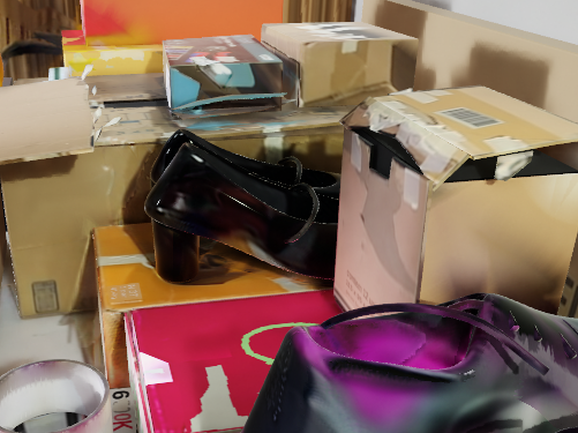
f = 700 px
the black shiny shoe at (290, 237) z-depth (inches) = 21
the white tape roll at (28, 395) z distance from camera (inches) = 18
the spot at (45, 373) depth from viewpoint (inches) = 18
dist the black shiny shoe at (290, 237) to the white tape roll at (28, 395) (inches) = 9
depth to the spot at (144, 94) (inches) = 31
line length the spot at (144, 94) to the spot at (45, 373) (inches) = 16
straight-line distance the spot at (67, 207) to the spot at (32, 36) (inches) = 29
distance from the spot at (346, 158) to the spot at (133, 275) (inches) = 8
